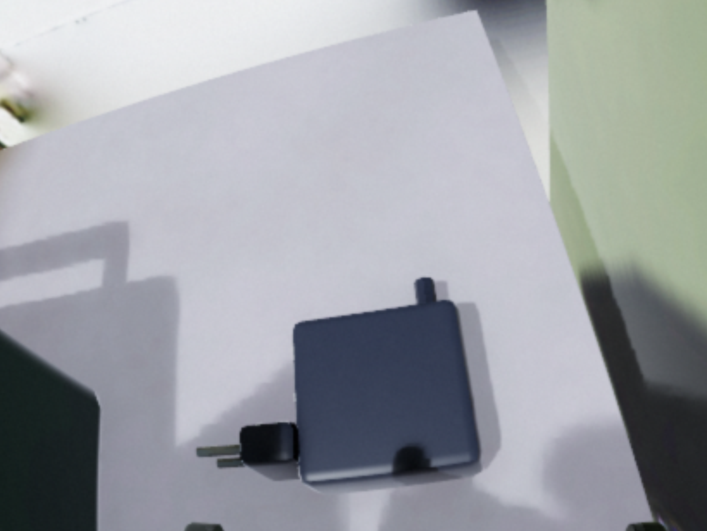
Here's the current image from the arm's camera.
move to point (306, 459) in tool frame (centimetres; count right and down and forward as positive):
[-4, 5, 7]
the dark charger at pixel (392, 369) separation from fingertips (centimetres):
10
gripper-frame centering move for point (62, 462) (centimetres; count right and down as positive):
[-14, 6]
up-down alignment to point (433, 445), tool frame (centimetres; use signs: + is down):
4
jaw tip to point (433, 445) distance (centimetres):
8
